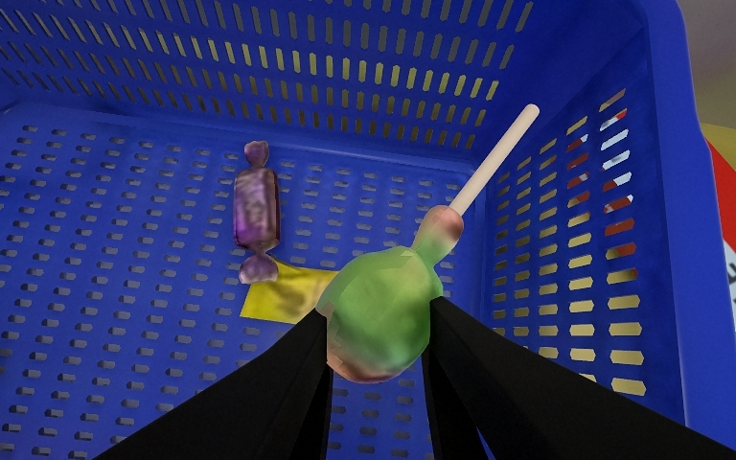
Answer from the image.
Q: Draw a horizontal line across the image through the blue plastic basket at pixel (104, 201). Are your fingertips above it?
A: no
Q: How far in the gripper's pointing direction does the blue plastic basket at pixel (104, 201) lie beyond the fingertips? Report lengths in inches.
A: approx. 5 inches
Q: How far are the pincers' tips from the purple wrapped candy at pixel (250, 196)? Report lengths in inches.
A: approx. 5 inches
